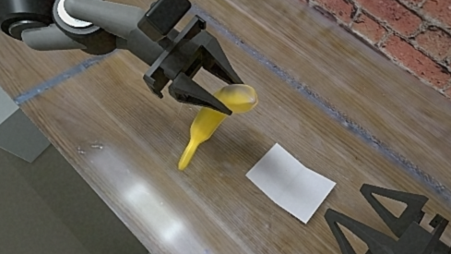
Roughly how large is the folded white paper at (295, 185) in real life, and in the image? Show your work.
Physical size ≈ 14.7 cm
Endpoints: (259, 160), (320, 203)
Apparent size = sqrt((320 - 259)^2 + (203 - 160)^2) = 75 px
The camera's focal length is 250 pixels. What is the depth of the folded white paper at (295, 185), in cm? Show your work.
Depth = focal length * physical size / apparent size = 250 * 14.7 / 75 = 49.0 cm
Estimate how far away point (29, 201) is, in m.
1.212
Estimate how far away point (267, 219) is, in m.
0.480
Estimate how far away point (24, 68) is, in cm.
55.2
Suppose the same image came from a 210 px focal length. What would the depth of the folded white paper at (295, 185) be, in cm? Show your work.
Depth = focal length * physical size / apparent size = 210 * 14.7 / 75 = 41.2 cm
